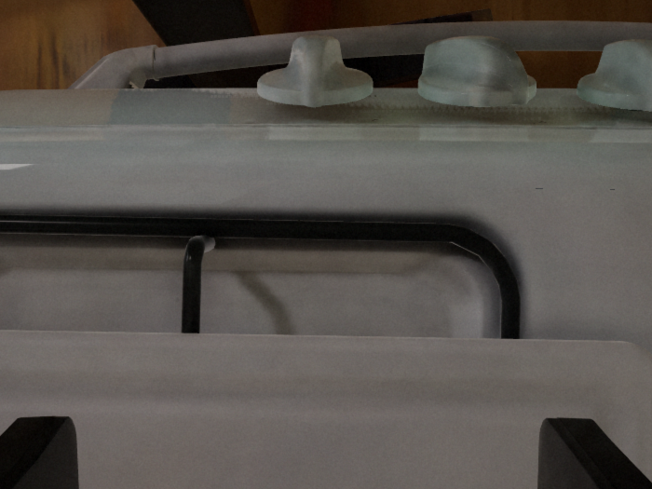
Input: How far away does the grating near x=88, y=224 sit from the point where this was shot in cm?
Output: 31.3 cm.
Input: Tell me whether the spot at pixel x=88, y=179 is closer to the camera than the knob near x=620, y=71. (Y/N)
Output: Y.
Input: From the camera, how far is the spot at pixel x=87, y=295 in cm?
Output: 34.0 cm.
Input: What's the distance to the spot at pixel x=510, y=366 from the camera position in cm?
Output: 27.2 cm.
Input: Please tell me the depth of the spot at pixel x=509, y=87 as seen from the camera. [cm]
Output: 35.2 cm.
Input: Give the depth of the spot at pixel x=395, y=473 relative to the camera. [cm]
Output: 27.1 cm.
